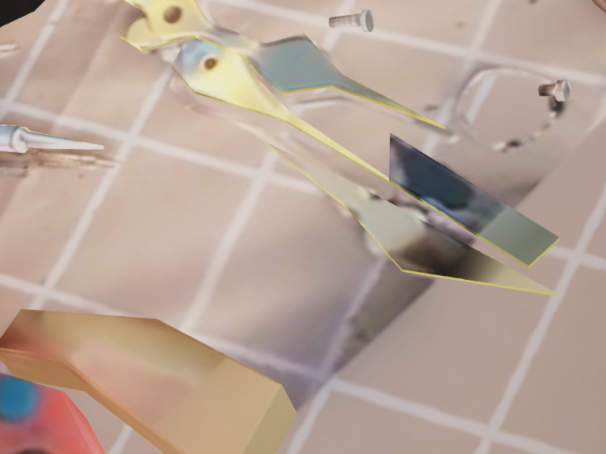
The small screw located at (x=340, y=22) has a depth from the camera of 17.3 inches.
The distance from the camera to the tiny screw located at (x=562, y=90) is 16.2 inches.
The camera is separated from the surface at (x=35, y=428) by 14.9 inches.
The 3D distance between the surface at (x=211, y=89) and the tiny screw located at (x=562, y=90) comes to 3.7 inches.
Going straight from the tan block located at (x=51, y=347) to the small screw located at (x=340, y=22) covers 4.7 inches.
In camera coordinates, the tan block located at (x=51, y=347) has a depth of 15.4 inches.
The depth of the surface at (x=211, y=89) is 17.3 inches.
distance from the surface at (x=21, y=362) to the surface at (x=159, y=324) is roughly 1.5 inches
